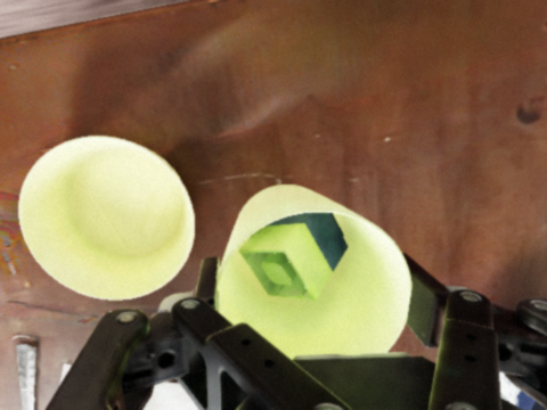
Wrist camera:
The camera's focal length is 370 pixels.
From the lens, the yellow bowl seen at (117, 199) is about 29 centimetres away.
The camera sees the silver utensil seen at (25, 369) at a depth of 33 centimetres.
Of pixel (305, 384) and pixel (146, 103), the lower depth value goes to pixel (305, 384).
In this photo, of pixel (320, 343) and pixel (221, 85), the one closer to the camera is pixel (320, 343).
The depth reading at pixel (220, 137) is 28 centimetres.
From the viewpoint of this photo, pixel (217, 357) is 9 centimetres away.
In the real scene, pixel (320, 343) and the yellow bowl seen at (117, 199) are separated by 20 centimetres, point to point.
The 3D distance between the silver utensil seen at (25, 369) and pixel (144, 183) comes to 22 centimetres.
